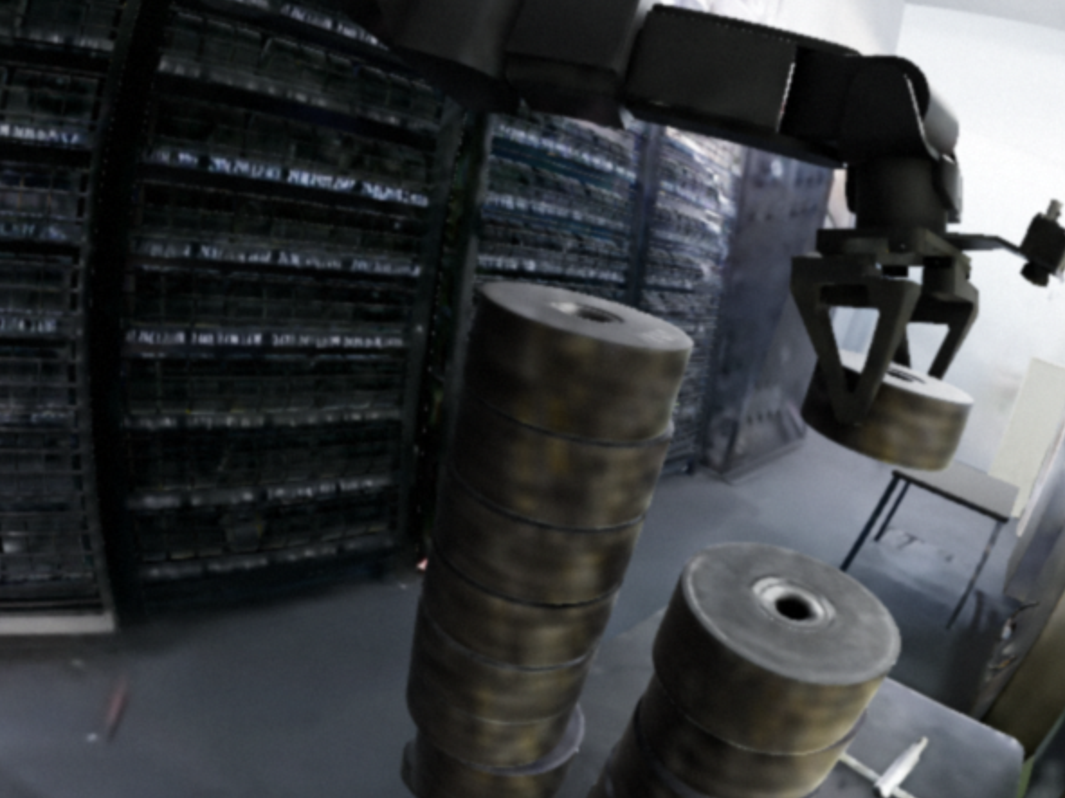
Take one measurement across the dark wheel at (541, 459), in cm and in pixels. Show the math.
Real size ≈ 9.1 cm
Endpoints: (450, 442), (657, 481)
Size in pixels = √((657 - 450)² + (481 - 442)²) = 211 px
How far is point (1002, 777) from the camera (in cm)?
36.3
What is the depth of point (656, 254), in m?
1.883
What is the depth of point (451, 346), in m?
1.297
